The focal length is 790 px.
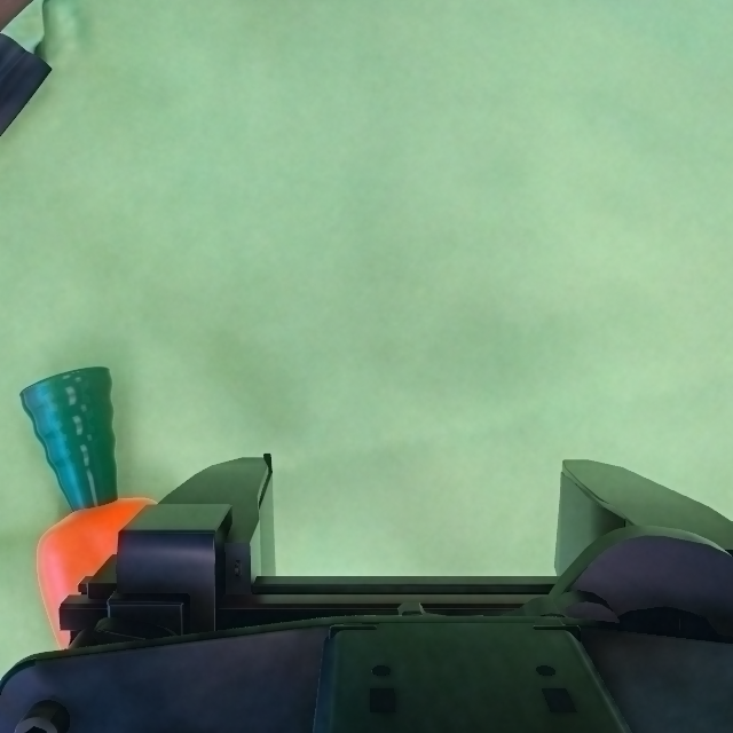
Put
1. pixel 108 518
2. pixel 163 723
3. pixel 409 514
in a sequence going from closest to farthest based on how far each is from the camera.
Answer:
pixel 163 723 → pixel 108 518 → pixel 409 514

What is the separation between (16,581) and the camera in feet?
0.61

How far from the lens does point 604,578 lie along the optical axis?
0.309 ft

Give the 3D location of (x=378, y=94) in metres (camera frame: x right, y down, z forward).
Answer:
(0.003, -0.074, 0.216)

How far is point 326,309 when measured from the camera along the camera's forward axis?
0.669 feet

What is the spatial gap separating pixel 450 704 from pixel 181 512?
5.2 cm

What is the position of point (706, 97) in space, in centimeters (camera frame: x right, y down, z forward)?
(9.4, -7.4, 22.0)

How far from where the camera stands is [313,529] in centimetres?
19.3

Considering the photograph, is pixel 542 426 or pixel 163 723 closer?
pixel 163 723

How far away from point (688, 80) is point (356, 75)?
9.2cm

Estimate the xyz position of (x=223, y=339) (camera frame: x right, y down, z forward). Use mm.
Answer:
(-36, -7, 201)

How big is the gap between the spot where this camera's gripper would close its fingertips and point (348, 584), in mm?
43

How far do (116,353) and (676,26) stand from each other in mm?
176

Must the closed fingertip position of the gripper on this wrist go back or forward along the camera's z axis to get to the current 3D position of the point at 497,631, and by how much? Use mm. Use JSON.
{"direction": "back", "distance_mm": 67}

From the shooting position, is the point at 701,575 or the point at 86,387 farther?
the point at 86,387

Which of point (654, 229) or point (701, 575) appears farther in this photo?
point (654, 229)

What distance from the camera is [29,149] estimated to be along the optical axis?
8.12 inches

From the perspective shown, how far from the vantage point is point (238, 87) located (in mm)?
214

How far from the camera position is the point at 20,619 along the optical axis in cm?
18.7

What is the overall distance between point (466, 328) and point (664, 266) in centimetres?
5.6

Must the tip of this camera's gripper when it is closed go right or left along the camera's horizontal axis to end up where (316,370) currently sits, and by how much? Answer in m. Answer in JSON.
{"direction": "left", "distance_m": 0.022}

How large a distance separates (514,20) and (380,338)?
3.89 inches

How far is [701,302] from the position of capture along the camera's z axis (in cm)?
20.8

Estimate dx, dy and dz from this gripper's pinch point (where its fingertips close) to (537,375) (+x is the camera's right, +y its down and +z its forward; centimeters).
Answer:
(3.4, -2.8, 5.1)

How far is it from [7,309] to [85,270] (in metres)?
0.02

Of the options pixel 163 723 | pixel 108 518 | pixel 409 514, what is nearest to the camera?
pixel 163 723

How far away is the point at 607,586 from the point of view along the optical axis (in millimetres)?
94
